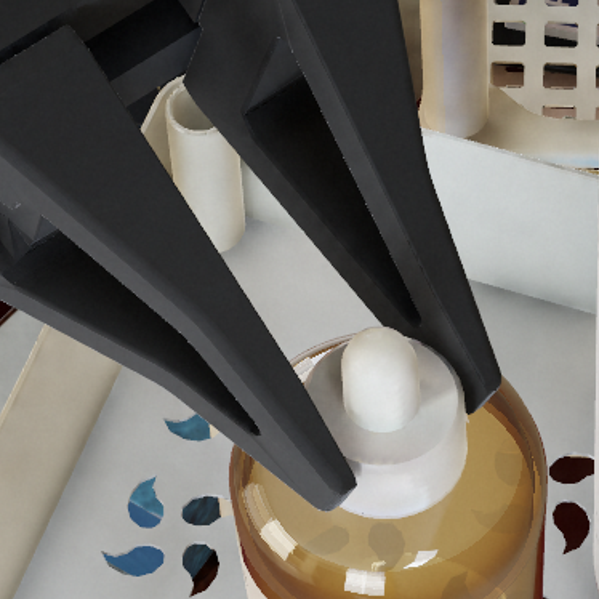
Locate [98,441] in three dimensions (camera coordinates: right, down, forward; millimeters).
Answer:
(-43, 30, 663)

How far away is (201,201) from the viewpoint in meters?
0.67

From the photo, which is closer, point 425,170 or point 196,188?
point 425,170

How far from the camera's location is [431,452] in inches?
17.58

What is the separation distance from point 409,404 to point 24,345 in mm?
487

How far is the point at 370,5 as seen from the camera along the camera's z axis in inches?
17.41

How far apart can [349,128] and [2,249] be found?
0.198 feet

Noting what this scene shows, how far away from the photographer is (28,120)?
16.69 inches

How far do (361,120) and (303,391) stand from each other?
3.9cm

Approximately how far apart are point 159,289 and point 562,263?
0.810 feet

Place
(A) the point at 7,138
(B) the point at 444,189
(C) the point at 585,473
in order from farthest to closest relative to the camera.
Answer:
(C) the point at 585,473, (B) the point at 444,189, (A) the point at 7,138

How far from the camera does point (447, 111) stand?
2.491 ft

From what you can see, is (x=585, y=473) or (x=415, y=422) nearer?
(x=415, y=422)

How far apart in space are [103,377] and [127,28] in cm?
19.5

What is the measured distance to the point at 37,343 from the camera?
624 mm

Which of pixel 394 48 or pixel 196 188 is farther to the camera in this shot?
pixel 196 188

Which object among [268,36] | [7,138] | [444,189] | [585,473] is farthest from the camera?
[585,473]

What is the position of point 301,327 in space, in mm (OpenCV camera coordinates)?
(1, 6, 677)

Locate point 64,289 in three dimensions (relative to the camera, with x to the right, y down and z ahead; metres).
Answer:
(-0.035, -0.002, 0.469)

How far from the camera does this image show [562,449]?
657 mm

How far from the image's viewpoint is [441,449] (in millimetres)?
447

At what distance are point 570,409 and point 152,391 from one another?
90 millimetres

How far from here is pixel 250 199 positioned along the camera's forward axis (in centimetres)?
69.0
